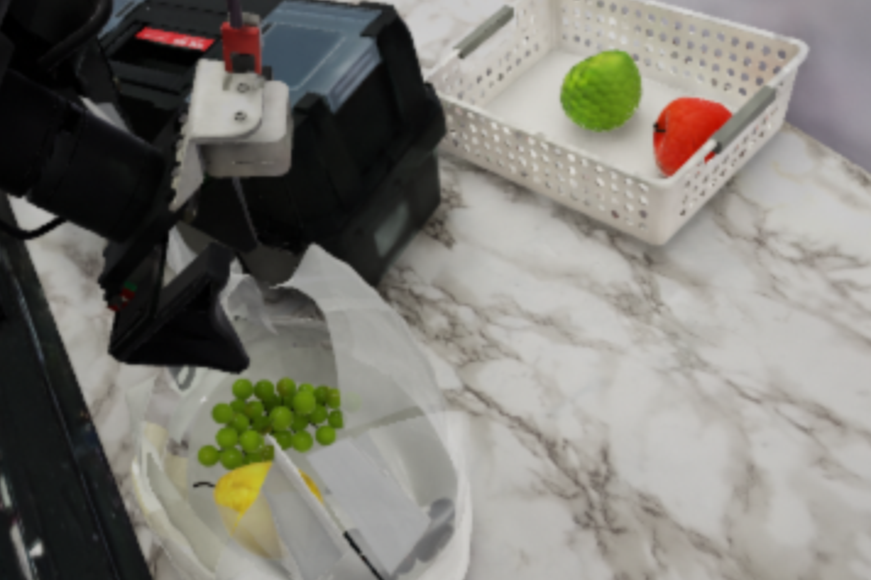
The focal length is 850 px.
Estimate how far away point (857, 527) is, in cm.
57.3
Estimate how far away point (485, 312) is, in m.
0.759
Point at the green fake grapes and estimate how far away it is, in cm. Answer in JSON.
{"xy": [236, 429], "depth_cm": 68.2}
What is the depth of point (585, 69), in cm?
80.2
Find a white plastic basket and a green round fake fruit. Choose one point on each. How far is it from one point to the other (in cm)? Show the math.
White plastic basket: pixel (500, 133), depth ≈ 79.3 cm
Green round fake fruit: pixel (607, 74), depth ≈ 79.4 cm
Offset in the image plane ≈ 11.5 cm
Depth offset = 79.4 − 79.3 = 0.1 cm
Distance = √(offset in the image plane² + depth offset²) = √(11.5² + 0.1²) = 11.5 cm
